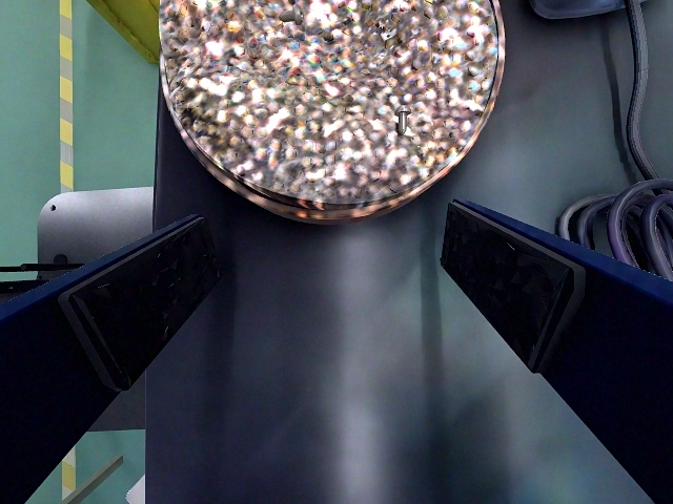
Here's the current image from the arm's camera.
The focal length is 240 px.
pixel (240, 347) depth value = 0.114 m.
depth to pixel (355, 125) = 0.087 m.
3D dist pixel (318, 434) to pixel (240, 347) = 0.054 m.
